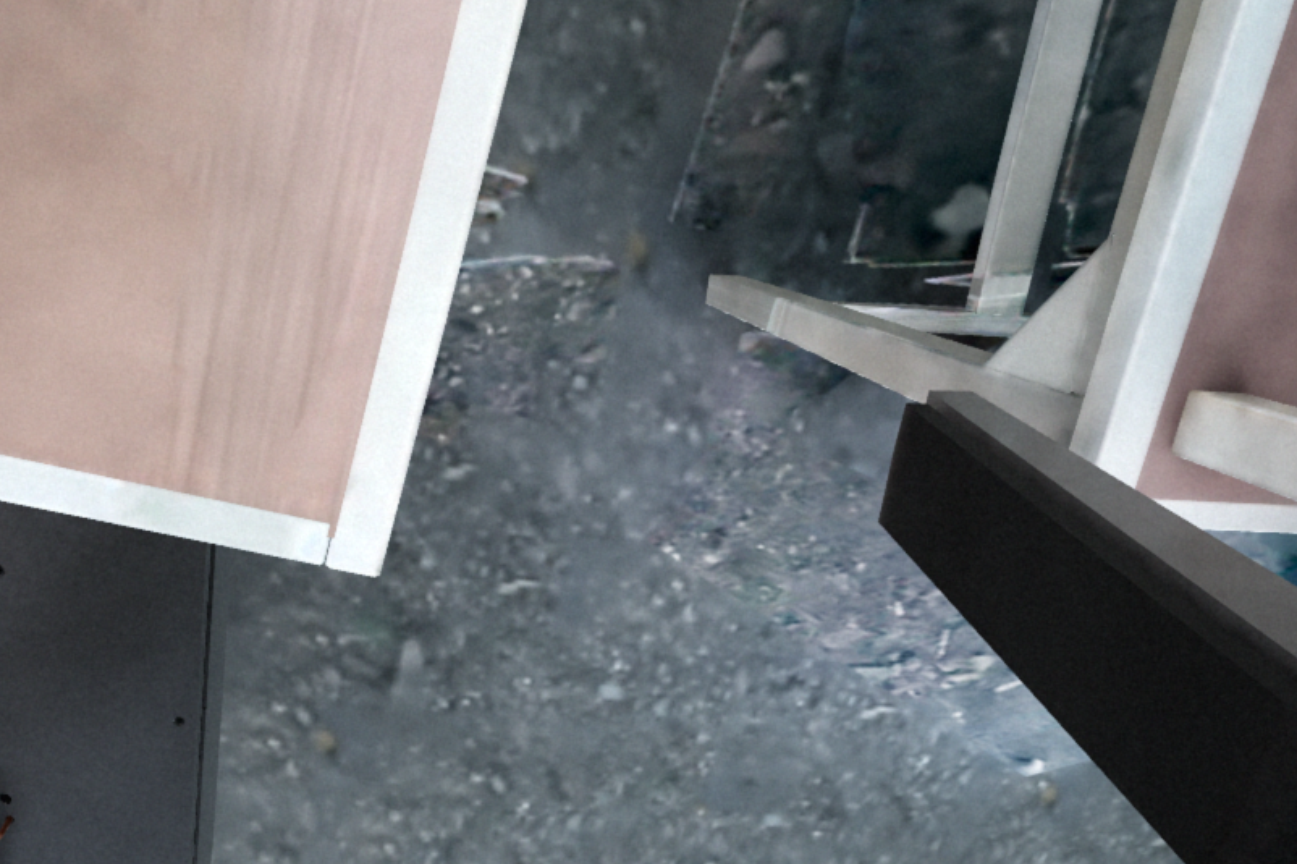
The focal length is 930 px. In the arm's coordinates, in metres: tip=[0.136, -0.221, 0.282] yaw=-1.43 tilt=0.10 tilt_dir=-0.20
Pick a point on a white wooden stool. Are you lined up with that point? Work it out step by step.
White wooden stool: pixel (1239, 421)
Spot straight below the gripper: (420, 217)
Offset right in the image ≈ 0.334 m
Offset up in the image ≈ -0.071 m
Image right, in the arm's axes = (cos(yaw), sin(yaw)) = (cos(-1.43), sin(-1.43)) = (0.140, -0.990)
Image up, in the arm's axes = (-sin(yaw), cos(yaw)) = (0.990, 0.140)
Move = offset right × image right + offset up × image up = 0.334 × (0.140, -0.990) + (-0.071) × (0.990, 0.140) = (-0.024, -0.341) m
Target = tip + move = (0.136, -0.221) + (-0.024, -0.341) = (0.112, -0.562) m
Length of the move = √((-0.024)² + (-0.341)²) = 0.342 m
Lined up (within 0.02 m)? 0.342 ≥ 0.02, so no
